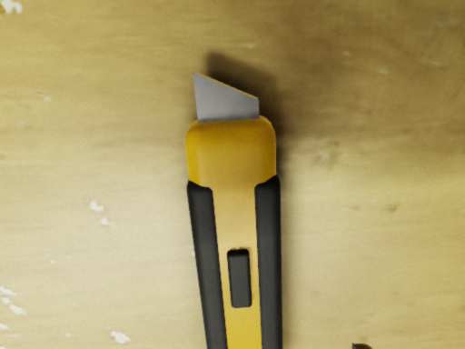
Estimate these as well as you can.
If you want to line up with point (333, 117), is it a left or a right move? right
What is the lateral distance, with direction, from the gripper tips to point (167, 183)? left: 28 millimeters
Please estimate the fingertips' distance from the box cutter. 54 millimeters
For the gripper to line up with point (249, 134), what vertical move in the gripper's frame is needed? up: 55 millimeters
